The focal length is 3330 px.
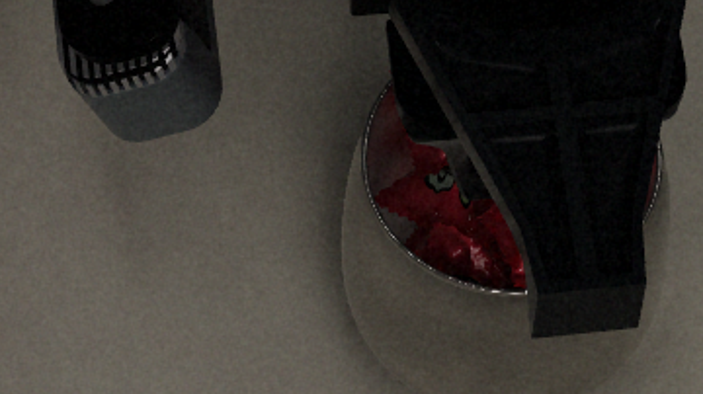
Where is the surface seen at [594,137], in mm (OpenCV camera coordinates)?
(44, -11, 606)

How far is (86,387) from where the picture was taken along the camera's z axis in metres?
0.777

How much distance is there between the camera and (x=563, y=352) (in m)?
0.729

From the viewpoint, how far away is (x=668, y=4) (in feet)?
2.012

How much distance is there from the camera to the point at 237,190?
0.800 metres

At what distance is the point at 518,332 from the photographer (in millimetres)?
718

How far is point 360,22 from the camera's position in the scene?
0.821 meters

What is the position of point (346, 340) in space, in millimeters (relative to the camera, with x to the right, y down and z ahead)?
(-1, 34, 782)

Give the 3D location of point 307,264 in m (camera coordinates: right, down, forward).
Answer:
(-0.010, 0.016, 0.791)

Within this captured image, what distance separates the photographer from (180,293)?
788mm

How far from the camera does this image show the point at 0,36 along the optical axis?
2.691ft

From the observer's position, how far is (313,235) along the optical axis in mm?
795
